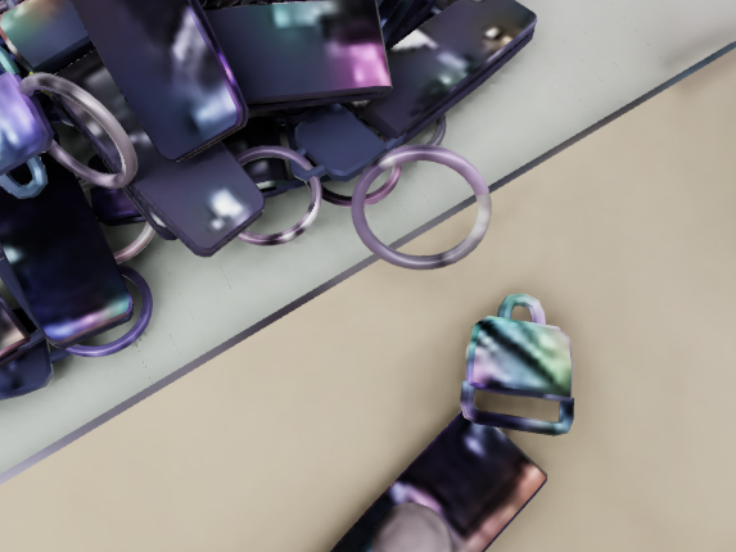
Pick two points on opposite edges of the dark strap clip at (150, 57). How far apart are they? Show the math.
Real span ≈ 2.0 cm
Edges: (113, 78), (210, 26)
Apparent span = √((210 − 113)² + (78 − 26)²) = 110 px
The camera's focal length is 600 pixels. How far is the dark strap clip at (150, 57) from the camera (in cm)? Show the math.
Distance from the camera = focal length × real span ÷ apparent span = 600 × 2.0 ÷ 110 = 10.9 cm
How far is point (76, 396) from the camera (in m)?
0.134
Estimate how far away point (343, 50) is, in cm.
12.1
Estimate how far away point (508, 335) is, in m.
0.111
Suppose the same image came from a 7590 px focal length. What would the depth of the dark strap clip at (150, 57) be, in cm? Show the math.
Distance from the camera = focal length × real span ÷ apparent span = 7590 × 2.0 ÷ 110 = 138.0 cm
